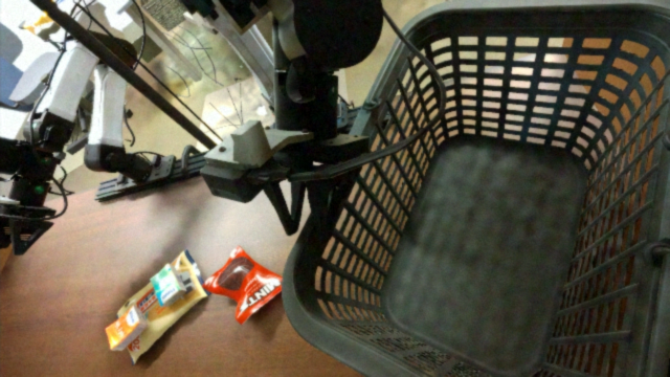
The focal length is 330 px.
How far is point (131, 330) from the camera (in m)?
0.657
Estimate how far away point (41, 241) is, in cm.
100.8
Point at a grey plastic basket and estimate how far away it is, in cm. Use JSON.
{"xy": [465, 302], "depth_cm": 48.6}
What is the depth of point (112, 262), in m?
0.848
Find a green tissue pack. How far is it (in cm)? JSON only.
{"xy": [163, 286], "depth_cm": 67.7}
